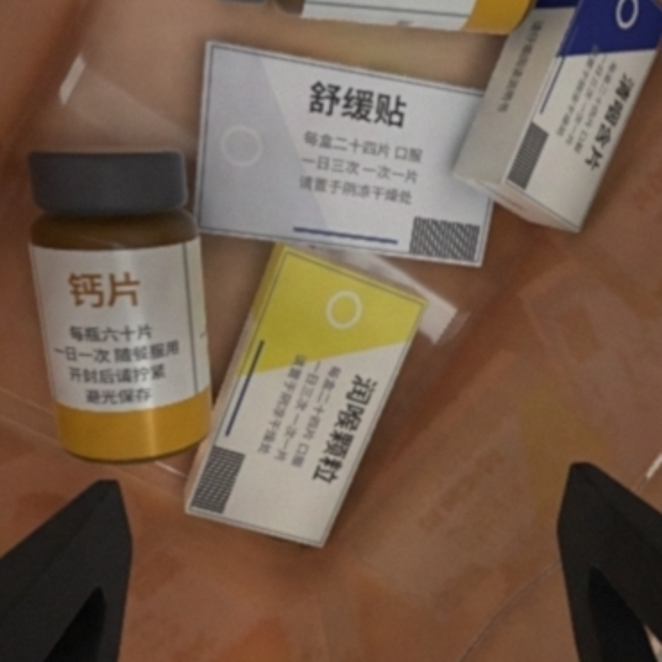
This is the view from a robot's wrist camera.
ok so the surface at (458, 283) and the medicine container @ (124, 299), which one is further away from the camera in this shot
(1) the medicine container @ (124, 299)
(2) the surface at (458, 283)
(2) the surface at (458, 283)
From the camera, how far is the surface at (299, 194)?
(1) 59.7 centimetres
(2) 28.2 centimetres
(2) 28.2 centimetres
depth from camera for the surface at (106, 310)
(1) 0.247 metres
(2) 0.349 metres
(1) 0.247 metres
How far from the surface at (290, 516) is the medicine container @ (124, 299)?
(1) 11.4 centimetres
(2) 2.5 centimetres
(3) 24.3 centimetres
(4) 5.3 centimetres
(1) 11.4 centimetres
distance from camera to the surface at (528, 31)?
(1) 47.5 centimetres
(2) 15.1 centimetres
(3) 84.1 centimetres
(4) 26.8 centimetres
(4) 26.8 centimetres
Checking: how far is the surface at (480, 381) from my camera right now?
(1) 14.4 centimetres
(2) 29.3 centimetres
(2) 29.3 centimetres
